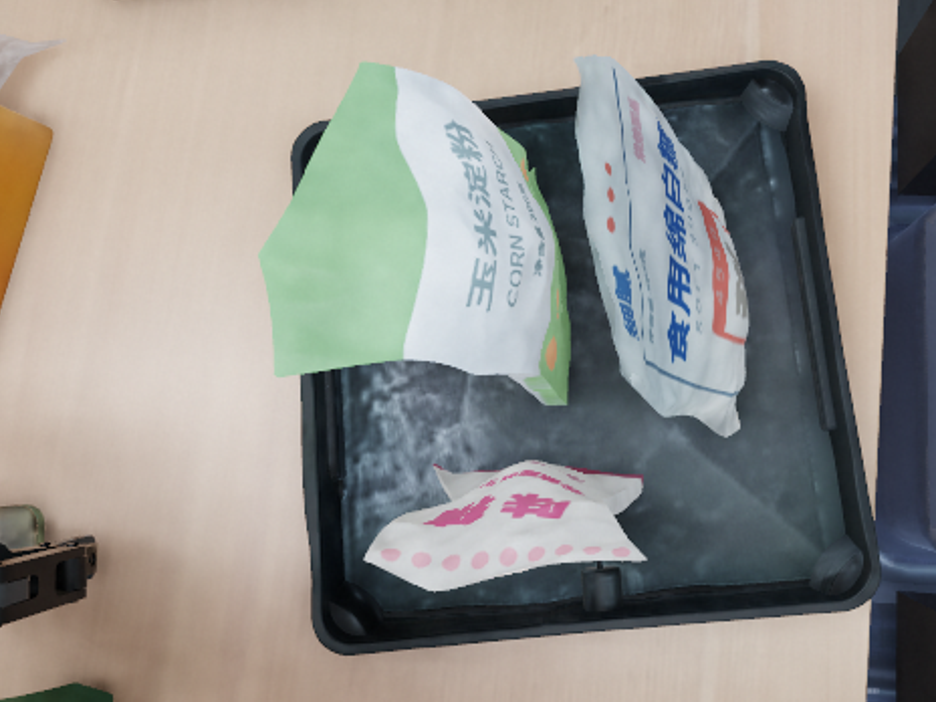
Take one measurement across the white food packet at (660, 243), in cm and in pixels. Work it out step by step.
Physical size ≈ 18.0 cm
Edge pixels: (615, 58), (706, 425)
Apparent size = √((706 - 615)² + (425 - 58)²) = 378 px
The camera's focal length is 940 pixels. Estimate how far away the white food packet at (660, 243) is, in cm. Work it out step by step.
Distance from the camera = focal length · physical size / apparent size = 940 · 18.0 / 378 = 44.8 cm
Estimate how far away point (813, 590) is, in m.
0.461
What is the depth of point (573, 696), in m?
0.476
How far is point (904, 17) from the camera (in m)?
1.269
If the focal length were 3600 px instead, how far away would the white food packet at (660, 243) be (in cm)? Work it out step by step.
Distance from the camera = focal length · physical size / apparent size = 3600 · 18.0 / 378 = 171.4 cm
